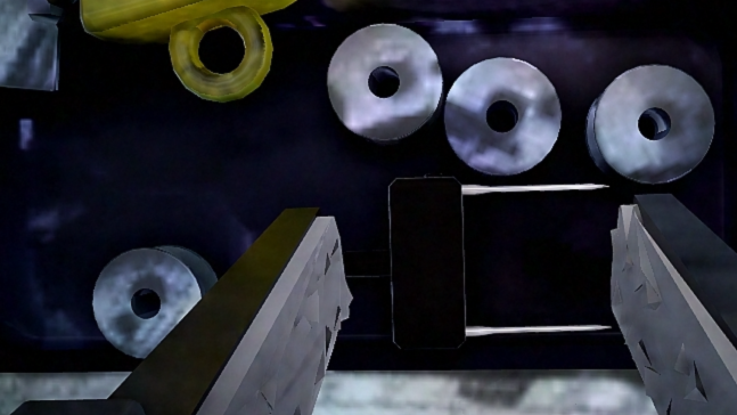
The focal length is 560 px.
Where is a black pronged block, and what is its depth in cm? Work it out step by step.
Location: (419, 286)
Edge pixels: (401, 177), (406, 348)
Span in pixels = √((406 − 401)² + (348 − 177)²) = 171 px
Physical span ≈ 3.3 cm
Distance = focal length × physical span / span in pixels = 560 × 3.3 / 171 = 10.8 cm
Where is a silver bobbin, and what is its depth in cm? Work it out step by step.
Location: (358, 51)
Edge pixels: (343, 41), (430, 128)
Span in pixels = √((430 − 343)² + (128 − 41)²) = 123 px
Physical span ≈ 2.3 cm
Distance = focal length × physical span / span in pixels = 560 × 2.3 / 123 = 10.5 cm
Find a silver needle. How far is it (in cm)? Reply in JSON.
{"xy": [471, 331], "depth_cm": 11.0}
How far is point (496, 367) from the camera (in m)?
0.102
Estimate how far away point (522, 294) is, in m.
0.114
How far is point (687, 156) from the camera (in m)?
0.102
